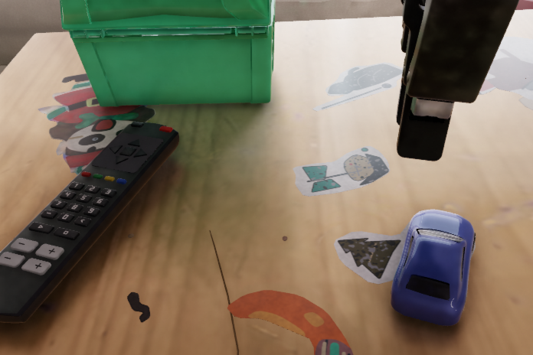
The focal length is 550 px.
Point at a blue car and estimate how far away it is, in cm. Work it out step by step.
Location: (446, 252)
Edge pixels: (400, 257), (468, 274)
Apparent size = √((468 - 400)² + (274 - 257)²) = 70 px
True size ≈ 3.1 cm
Distance = focal length · true size / apparent size = 550 · 3.1 / 70 = 24.4 cm
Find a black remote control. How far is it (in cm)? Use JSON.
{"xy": [132, 152], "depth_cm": 33.1}
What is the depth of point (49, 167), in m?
0.353
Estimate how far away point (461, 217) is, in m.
0.281
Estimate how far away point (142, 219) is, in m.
0.310
